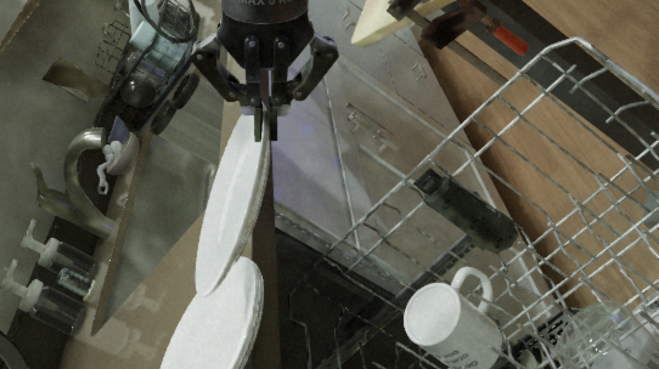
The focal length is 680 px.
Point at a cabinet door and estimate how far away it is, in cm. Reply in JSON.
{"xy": [362, 160], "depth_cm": 134.0}
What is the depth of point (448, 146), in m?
1.819
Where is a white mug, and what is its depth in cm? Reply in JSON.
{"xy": [443, 331], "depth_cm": 80.9}
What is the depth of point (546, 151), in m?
1.873
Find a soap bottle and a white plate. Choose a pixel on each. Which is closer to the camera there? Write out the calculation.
Soap bottle: at (61, 256), depth ~ 139.8 cm
White plate: at (232, 177), depth ~ 72.9 cm
Depths: 72.9 < 139.8
Answer: white plate
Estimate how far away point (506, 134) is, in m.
2.059
